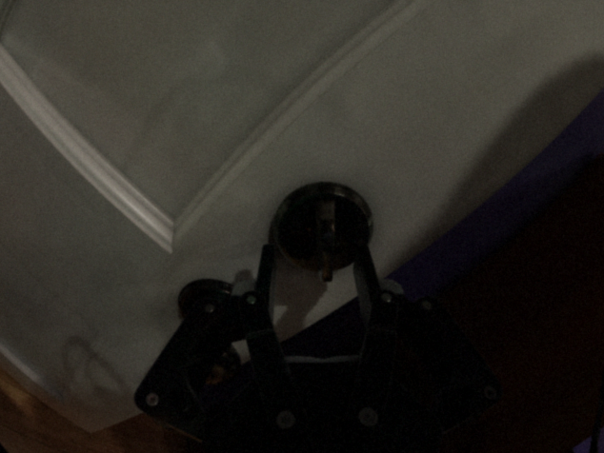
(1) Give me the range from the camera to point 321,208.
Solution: About 6.1 inches.
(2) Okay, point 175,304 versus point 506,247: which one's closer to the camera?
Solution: Point 175,304.
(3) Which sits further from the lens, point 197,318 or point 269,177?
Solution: Point 269,177.
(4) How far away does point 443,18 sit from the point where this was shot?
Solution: About 4.5 inches.
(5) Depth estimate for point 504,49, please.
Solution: About 4.7 inches.
